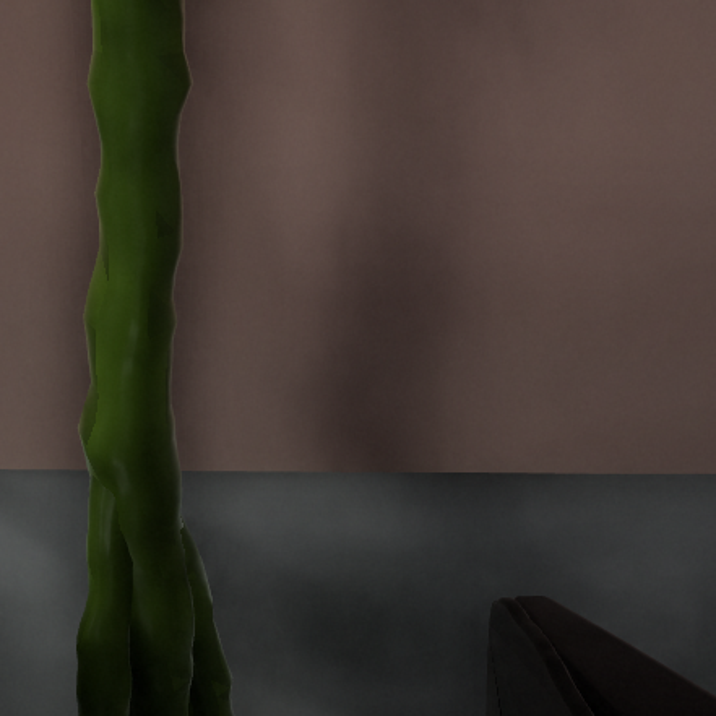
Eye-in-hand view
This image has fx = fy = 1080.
d(pixel 111,270, pixel 254,497) (centimetres):
4
estimated depth of pixel 112,297 (centimetres):
6
further back: pixel 515,229 or pixel 403,575:
pixel 403,575
pixel 112,297 / pixel 403,575 distance (centimetres):
5
pixel 254,497 observed depth (centimetres):
10
